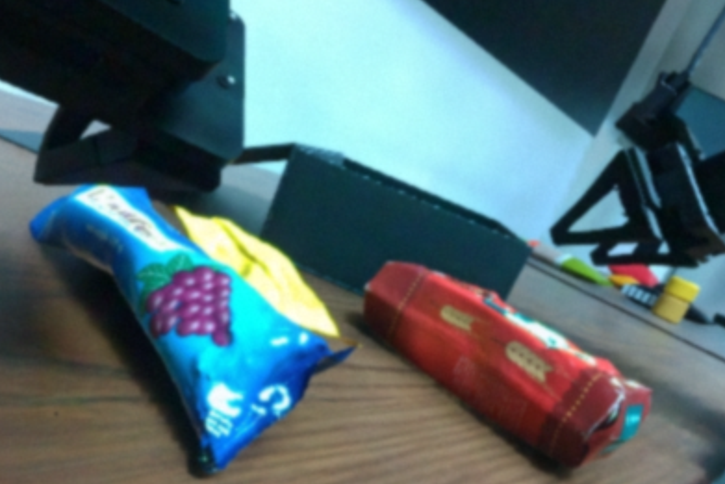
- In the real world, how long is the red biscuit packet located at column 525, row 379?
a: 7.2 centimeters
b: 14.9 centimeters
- b
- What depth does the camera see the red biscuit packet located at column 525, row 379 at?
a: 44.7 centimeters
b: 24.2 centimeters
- b
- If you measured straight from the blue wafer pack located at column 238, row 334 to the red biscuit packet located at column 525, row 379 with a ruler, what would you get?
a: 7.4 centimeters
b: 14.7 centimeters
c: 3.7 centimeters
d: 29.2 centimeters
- b
